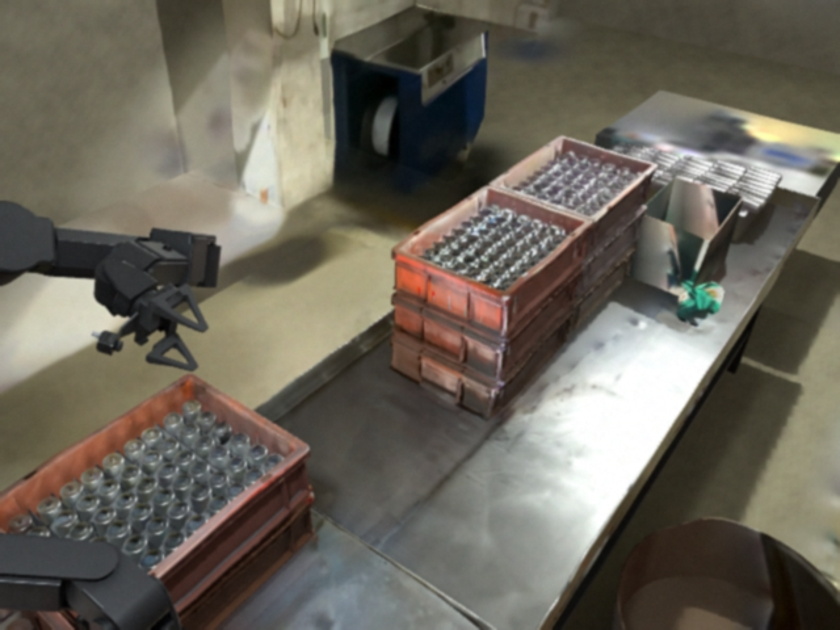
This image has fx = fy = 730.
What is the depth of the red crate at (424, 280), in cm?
170.7
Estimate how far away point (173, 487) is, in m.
1.165
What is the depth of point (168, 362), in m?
1.172
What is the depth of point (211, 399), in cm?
130.4
